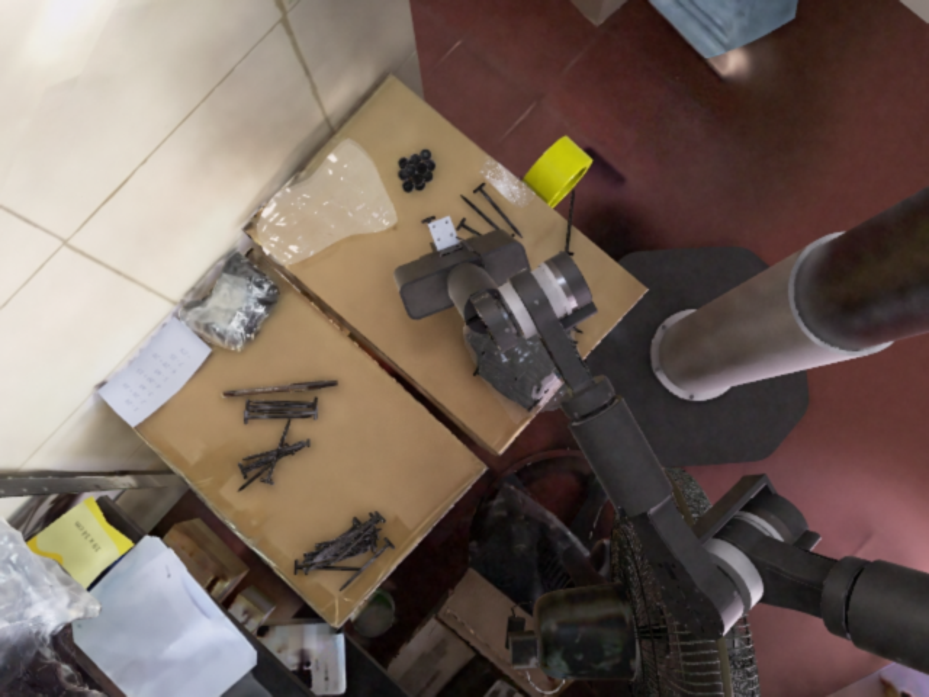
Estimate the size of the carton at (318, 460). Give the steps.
Physical size: about 37.4 cm
Edge pixels: (207, 356), (413, 550)
Size in the image = sqrt((413 - 207)^2 + (550 - 356)^2) = 283 px
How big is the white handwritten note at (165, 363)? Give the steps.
Physical size: about 14.2 cm
Edge pixels: (116, 412), (195, 334)
Size in the image = sqrt((195 - 116)^2 + (412 - 334)^2) = 111 px
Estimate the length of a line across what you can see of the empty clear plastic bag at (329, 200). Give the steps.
Physical size: about 17.6 cm
Edge pixels: (257, 233), (380, 177)
Size in the image = sqrt((380 - 257)^2 + (233 - 177)^2) = 135 px
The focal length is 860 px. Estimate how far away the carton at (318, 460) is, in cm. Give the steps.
Distance from the camera = focal length * physical size / size in the image = 860 * 37.4 / 283 = 113.7 cm
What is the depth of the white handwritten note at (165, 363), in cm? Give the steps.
Distance from the camera = focal length * physical size / size in the image = 860 * 14.2 / 111 = 110.0 cm
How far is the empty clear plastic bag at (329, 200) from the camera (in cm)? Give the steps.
Distance from the camera = focal length * physical size / size in the image = 860 * 17.6 / 135 = 112.1 cm
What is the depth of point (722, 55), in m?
2.135
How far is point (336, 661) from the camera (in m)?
1.541
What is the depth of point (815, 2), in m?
2.155
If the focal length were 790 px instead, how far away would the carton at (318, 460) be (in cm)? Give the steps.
Distance from the camera = focal length * physical size / size in the image = 790 * 37.4 / 283 = 104.4 cm
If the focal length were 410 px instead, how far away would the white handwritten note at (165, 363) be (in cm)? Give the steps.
Distance from the camera = focal length * physical size / size in the image = 410 * 14.2 / 111 = 52.5 cm
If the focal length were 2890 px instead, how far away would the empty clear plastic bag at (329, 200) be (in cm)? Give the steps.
Distance from the camera = focal length * physical size / size in the image = 2890 * 17.6 / 135 = 376.8 cm
